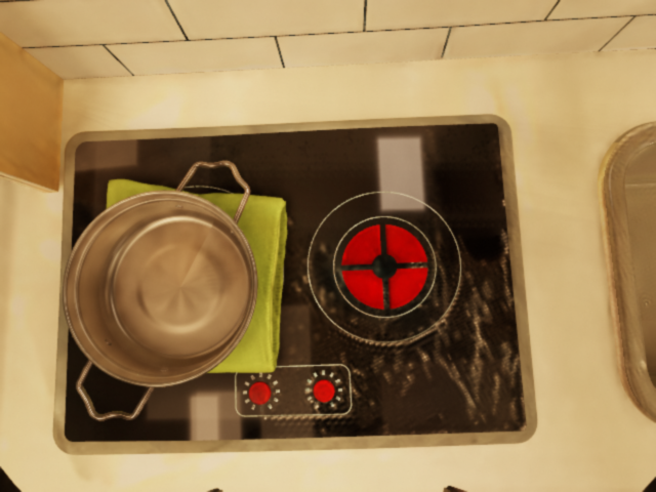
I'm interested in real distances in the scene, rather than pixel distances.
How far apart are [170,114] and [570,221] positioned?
0.257m

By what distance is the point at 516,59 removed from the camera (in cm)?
26.5

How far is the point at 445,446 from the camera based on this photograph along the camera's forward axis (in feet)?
0.791

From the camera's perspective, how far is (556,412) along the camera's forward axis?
0.241m

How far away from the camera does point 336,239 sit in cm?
25.2

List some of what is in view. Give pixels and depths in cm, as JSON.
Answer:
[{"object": "pot", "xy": [167, 306], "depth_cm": 23.8}]

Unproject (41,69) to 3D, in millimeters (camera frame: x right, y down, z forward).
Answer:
(-173, -107, 254)

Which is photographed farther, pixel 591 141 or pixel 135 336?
pixel 591 141

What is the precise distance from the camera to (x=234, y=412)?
24.3cm

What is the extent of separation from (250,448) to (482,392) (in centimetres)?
13.6

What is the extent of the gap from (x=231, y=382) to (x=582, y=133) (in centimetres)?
26.0

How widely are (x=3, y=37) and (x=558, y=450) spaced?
38.0 centimetres

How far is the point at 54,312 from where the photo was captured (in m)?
0.257

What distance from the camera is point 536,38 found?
24.8 centimetres

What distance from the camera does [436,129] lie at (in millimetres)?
258

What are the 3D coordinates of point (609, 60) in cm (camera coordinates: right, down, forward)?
(17.6, -11.6, 26.3)
